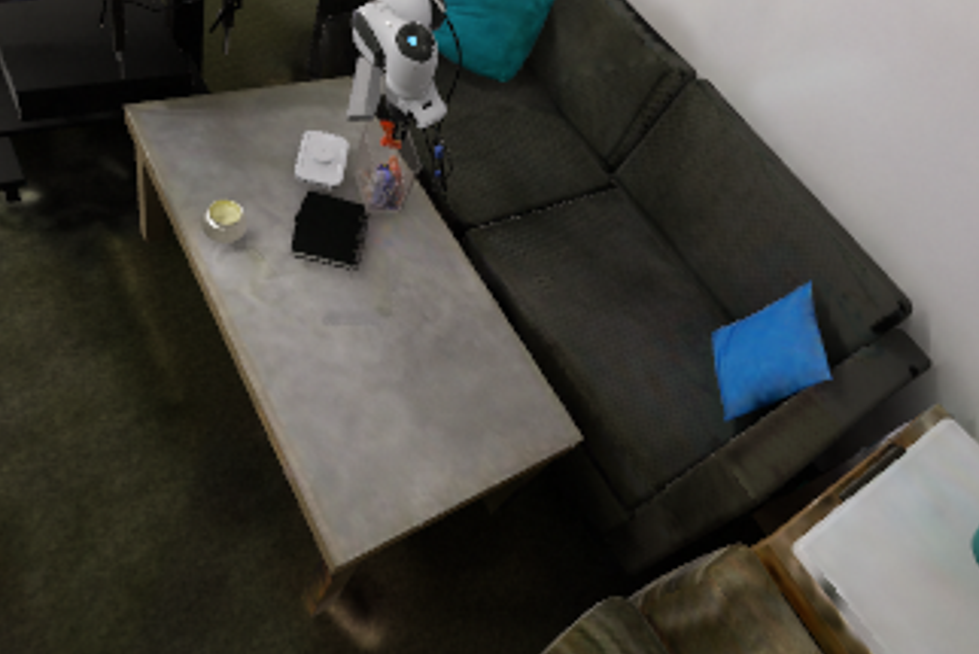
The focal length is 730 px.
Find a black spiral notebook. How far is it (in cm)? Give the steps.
Pixel: (335, 220)
Edge pixels: (295, 222), (364, 238)
Apparent span = sqrt((364 - 295)^2 + (238 - 222)^2) = 71 px
True span: about 14.8 cm
Distance from the camera = focal length * true span / apparent span = 730 * 14.8 / 71 = 152.2 cm
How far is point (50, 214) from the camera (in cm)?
188.3
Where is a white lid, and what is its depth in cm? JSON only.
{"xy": [314, 171], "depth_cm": 163.8}
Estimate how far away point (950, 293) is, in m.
1.697
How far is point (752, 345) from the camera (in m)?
1.692
